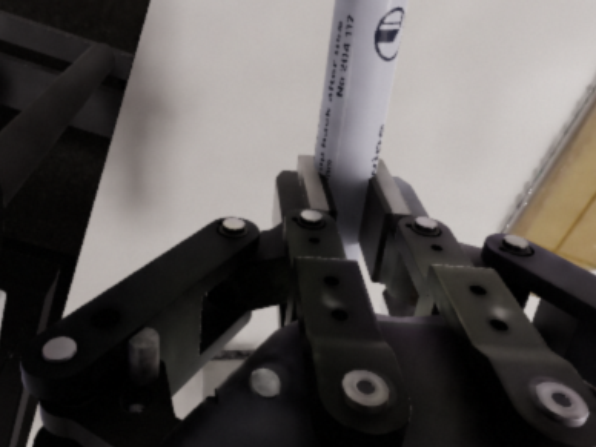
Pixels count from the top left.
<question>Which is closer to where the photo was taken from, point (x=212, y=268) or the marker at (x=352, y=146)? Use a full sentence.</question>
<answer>Measured from the camera, the closer of point (x=212, y=268) and the marker at (x=352, y=146) is point (x=212, y=268).</answer>
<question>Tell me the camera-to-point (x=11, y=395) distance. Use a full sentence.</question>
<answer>Relative to the camera, point (x=11, y=395) sits at a depth of 92.9 centimeters.</answer>
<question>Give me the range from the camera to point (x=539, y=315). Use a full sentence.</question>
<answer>The z-distance from the camera to point (x=539, y=315) is 13.2 centimeters.</answer>
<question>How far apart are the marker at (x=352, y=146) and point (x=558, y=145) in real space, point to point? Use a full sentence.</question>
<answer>A string stretched from the marker at (x=352, y=146) to point (x=558, y=145) would measure 14.4 centimeters.</answer>
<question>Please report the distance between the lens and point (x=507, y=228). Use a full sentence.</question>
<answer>Relative to the camera, point (x=507, y=228) sits at a depth of 26.7 centimeters.</answer>
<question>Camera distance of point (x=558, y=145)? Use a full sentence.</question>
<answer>The distance between the lens and point (x=558, y=145) is 25.0 centimeters.</answer>
